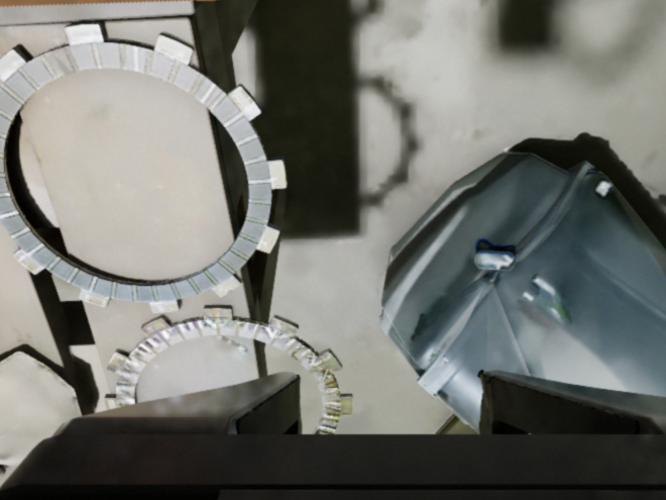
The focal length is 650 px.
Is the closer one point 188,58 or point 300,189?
point 188,58

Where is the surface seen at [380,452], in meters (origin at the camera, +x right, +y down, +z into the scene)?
(0.005, 0.019, 0.060)

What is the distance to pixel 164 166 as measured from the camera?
25.3cm

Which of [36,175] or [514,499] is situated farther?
[36,175]

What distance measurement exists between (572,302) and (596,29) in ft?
0.749

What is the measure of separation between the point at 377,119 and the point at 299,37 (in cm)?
9.7

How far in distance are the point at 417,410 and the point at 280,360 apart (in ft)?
0.590

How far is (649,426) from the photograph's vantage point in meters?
0.069

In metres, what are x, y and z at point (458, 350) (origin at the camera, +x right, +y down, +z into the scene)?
(0.105, 0.083, 0.537)

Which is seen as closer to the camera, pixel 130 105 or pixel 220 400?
pixel 220 400

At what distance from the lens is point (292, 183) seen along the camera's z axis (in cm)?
61.4

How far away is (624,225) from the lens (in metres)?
0.509

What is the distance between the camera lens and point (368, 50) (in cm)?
54.8

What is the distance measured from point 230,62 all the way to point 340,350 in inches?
15.48

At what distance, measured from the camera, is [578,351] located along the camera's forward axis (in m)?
0.482

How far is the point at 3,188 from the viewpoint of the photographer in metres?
0.252

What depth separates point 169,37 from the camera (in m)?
0.225
